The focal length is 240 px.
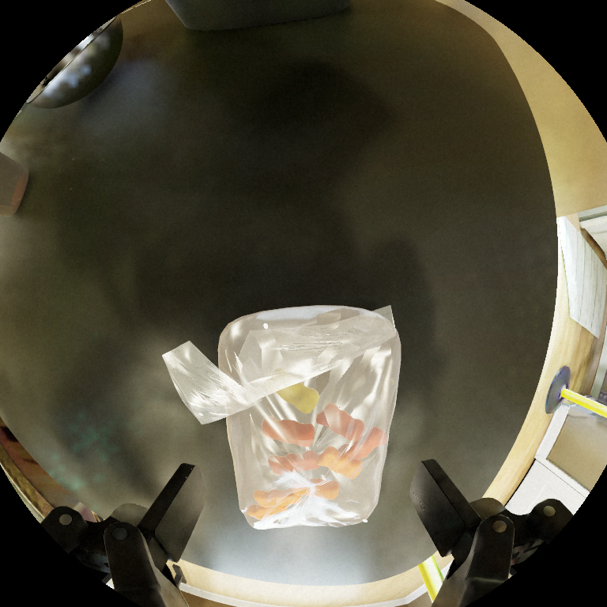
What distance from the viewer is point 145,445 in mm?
116

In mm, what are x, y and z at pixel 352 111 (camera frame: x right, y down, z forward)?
(29, -113, 106)

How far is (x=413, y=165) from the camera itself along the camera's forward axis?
0.107 m

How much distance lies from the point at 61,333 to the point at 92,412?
66 mm

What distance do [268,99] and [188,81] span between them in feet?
0.241

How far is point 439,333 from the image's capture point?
112 mm

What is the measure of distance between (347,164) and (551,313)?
187 millimetres

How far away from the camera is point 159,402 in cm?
11.4

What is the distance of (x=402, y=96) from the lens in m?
0.104

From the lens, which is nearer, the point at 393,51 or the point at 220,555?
the point at 393,51

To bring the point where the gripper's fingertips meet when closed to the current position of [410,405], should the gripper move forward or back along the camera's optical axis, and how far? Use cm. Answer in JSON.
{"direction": "forward", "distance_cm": 2.9}

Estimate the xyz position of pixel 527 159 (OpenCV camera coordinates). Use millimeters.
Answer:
(185, -119, 105)

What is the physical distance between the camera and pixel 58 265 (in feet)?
0.362

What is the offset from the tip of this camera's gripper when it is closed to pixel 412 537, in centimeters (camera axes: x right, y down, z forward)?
(9.6, 14.0, 3.7)

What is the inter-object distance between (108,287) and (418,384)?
19.0 cm

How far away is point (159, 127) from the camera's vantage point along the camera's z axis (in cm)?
10.6

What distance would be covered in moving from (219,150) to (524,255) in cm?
20.4

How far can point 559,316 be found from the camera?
31.93 inches

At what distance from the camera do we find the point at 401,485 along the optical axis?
117 mm

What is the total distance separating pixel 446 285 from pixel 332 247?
6.5 centimetres

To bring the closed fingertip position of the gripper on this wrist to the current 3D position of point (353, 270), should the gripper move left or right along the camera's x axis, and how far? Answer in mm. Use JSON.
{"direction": "right", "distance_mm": 22}

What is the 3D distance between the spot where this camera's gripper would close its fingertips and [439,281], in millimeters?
111

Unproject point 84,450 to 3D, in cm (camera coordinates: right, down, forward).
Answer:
(-20.1, 13.5, 11.8)
